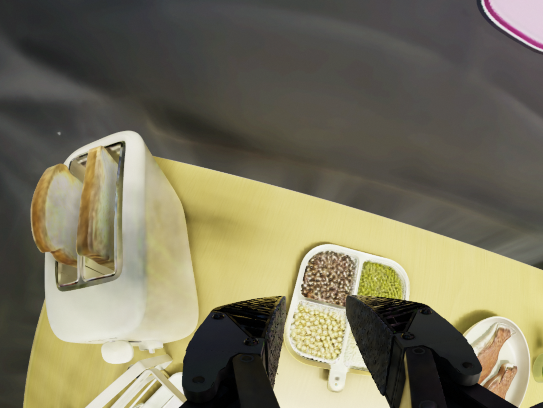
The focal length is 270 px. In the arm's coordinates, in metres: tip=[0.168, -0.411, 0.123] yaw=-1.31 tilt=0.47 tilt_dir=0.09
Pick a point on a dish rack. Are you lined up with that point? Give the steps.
Dish rack: at (134, 388)
Where the gripper would land: (292, 319)
Gap right in the image ~ -0.187 m
Gap up in the image ~ -0.102 m
Image right, in the arm's axes = (cos(yaw), sin(yaw)) = (cos(-1.31), sin(-1.31)) = (0.258, -0.966)
Image up, in the arm's axes = (-sin(yaw), cos(yaw)) = (0.966, 0.258)
Move = gap right * image right + gap up * image up = -0.187 * (0.258, -0.966) + (-0.102) * (0.966, 0.258) = (-0.147, 0.154) m
Goal = tip + move = (0.168, -0.411) + (-0.147, 0.154) = (0.021, -0.257) m
Distance to move = sqrt((-0.147)**2 + 0.154**2) = 0.213 m
Lined up (within 0.02 m)? 0.213 >= 0.02, so no
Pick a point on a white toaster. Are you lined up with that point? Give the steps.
White toaster: at (150, 234)
Where the gripper would land: (292, 319)
Gap right in the image ~ -0.142 m
Gap up in the image ~ 0.064 m
Image right, in the arm's axes = (cos(yaw), sin(yaw)) = (cos(-1.31), sin(-1.31)) = (0.258, -0.966)
Image up, in the arm's axes = (-sin(yaw), cos(yaw)) = (0.966, 0.258)
Move = gap right * image right + gap up * image up = -0.142 * (0.258, -0.966) + 0.064 * (0.966, 0.258) = (0.025, 0.154) m
Goal = tip + move = (0.168, -0.411) + (0.025, 0.154) = (0.193, -0.257) m
Distance to move = sqrt(0.025**2 + 0.154**2) = 0.156 m
Lined up (within 0.02 m)? 0.156 >= 0.02, so no
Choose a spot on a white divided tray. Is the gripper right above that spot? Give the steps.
White divided tray: at (335, 371)
Where the gripper would land: (292, 319)
Gap right in the image ~ 0.056 m
Gap up in the image ~ -0.070 m
Image right, in the arm's axes = (cos(yaw), sin(yaw)) = (cos(-1.31), sin(-1.31)) = (0.258, -0.966)
Image up, in the arm's axes = (-sin(yaw), cos(yaw)) = (0.966, 0.258)
Move = gap right * image right + gap up * image up = 0.056 * (0.258, -0.966) + (-0.070) * (0.966, 0.258) = (-0.053, -0.072) m
Goal = tip + move = (0.168, -0.411) + (-0.053, -0.072) = (0.115, -0.483) m
Distance to move = sqrt((-0.053)**2 + (-0.072)**2) = 0.089 m
Lined up (within 0.02 m)? 0.089 >= 0.02, so no
